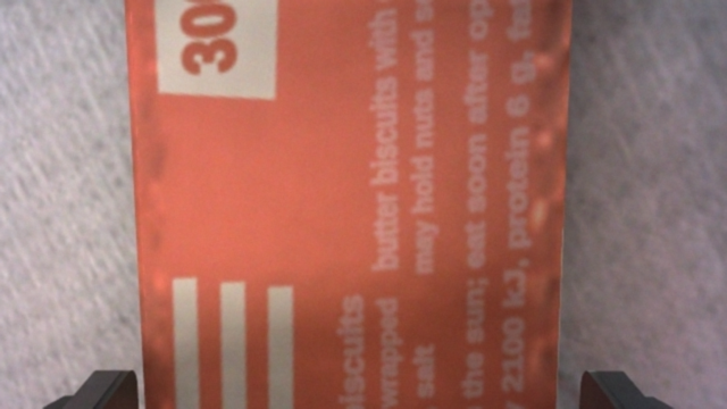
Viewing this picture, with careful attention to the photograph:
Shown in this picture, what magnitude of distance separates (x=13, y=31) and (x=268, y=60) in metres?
0.098

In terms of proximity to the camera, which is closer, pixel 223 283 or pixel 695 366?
pixel 223 283

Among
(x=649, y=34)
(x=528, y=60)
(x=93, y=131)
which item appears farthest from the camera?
(x=93, y=131)

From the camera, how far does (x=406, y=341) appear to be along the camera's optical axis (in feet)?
0.484

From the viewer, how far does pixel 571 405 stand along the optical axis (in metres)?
0.192

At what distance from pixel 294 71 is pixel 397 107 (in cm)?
2.0

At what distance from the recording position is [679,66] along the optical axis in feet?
0.572

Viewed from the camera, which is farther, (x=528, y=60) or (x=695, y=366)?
(x=695, y=366)

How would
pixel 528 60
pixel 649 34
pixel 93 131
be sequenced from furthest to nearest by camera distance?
pixel 93 131, pixel 649 34, pixel 528 60

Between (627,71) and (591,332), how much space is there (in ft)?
0.203

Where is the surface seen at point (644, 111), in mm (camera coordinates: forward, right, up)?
(177, 64, 21)

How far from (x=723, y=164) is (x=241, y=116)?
108mm

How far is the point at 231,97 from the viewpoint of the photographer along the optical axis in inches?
5.78

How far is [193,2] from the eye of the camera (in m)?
0.145

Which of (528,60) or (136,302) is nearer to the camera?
(528,60)

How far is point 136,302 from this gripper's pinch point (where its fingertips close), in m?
0.081

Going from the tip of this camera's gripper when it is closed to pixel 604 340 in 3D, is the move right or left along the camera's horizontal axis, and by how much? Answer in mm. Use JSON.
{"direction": "right", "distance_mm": 59}

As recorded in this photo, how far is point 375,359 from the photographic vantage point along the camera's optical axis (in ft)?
0.489

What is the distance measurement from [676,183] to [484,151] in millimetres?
64

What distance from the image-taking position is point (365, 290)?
147 mm

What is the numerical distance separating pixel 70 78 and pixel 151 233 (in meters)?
0.072

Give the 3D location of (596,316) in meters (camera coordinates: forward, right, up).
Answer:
(0.187, 0.056, -0.027)

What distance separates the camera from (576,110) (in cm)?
18.0

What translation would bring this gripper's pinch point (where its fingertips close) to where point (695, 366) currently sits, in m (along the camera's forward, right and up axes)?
(0.027, 0.079, 0.002)

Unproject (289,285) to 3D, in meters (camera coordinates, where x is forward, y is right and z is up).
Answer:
(0.150, -0.014, -0.016)

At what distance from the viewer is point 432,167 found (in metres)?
0.141

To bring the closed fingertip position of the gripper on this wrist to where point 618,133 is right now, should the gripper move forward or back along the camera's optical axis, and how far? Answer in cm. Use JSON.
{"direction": "forward", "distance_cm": 2.2}
